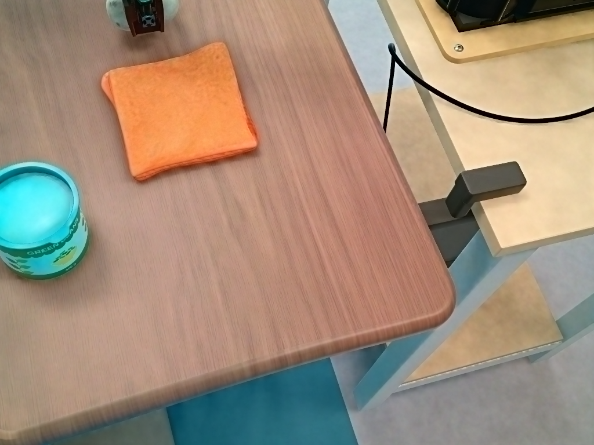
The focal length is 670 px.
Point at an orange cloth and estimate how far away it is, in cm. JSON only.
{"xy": [183, 122], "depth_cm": 53.8}
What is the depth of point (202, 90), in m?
0.555
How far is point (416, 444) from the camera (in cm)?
114.5
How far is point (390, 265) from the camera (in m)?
0.513
